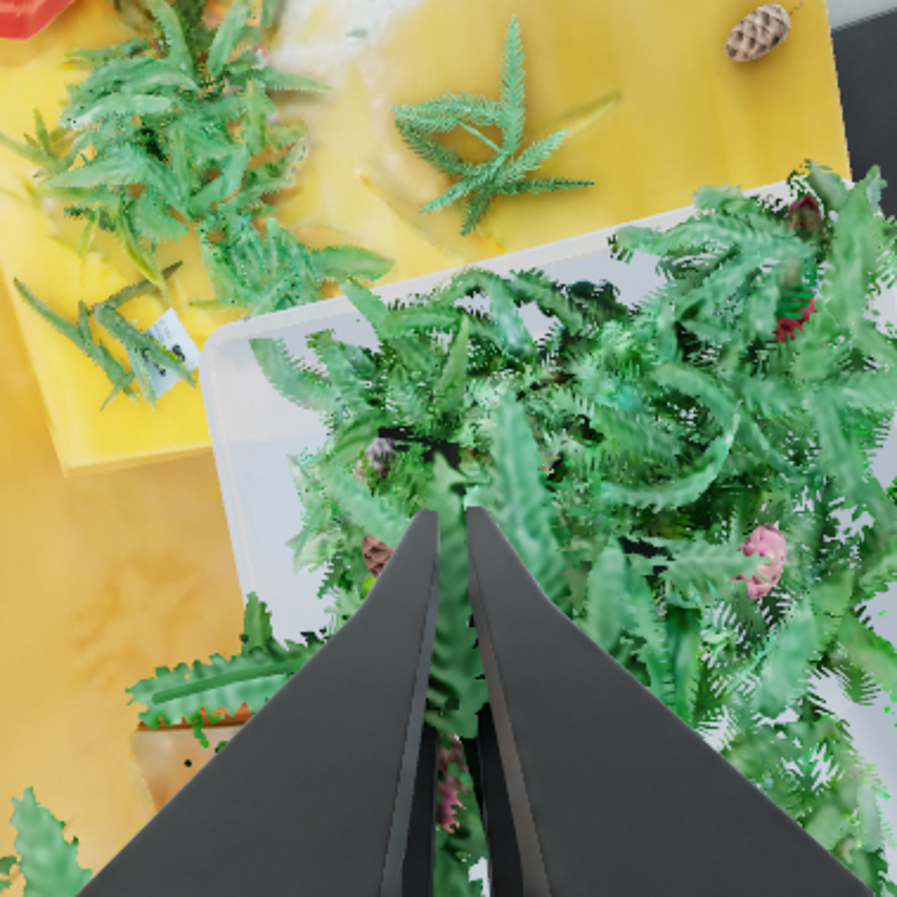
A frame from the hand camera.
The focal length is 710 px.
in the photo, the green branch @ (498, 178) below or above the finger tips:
above
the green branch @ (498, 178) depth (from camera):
0.41 meters
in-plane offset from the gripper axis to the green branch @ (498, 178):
right by 0.03 meters and down by 0.03 meters
